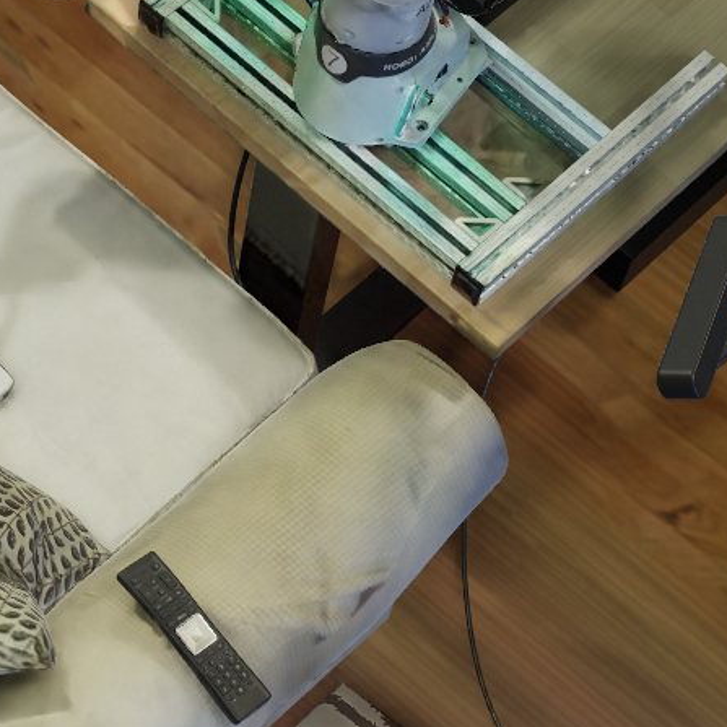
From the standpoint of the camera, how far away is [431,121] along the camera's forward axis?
2.622 metres

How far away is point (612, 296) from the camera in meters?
3.484

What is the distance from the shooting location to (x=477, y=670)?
3.160m

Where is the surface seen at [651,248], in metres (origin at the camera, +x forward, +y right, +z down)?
(3.300, 0.387, -0.155)

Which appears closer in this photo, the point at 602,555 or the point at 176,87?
the point at 176,87

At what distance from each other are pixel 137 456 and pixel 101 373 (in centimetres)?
10.7

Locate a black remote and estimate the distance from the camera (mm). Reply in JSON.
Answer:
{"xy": [192, 622], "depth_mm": 2391}

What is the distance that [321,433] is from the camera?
8.403 feet

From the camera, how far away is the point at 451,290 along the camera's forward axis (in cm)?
258.0

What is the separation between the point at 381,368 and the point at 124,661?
45.6 cm

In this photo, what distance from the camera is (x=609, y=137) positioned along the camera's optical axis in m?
2.656

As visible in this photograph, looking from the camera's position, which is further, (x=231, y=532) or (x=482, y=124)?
(x=482, y=124)

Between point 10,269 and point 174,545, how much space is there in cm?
48.2

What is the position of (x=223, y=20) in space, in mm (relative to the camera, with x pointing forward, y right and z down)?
(2717, -156, -381)

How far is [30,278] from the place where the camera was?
279.5 cm

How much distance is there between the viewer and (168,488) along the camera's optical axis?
2.717 meters

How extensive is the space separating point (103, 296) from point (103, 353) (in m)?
0.072

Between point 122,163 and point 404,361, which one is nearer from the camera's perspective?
point 404,361
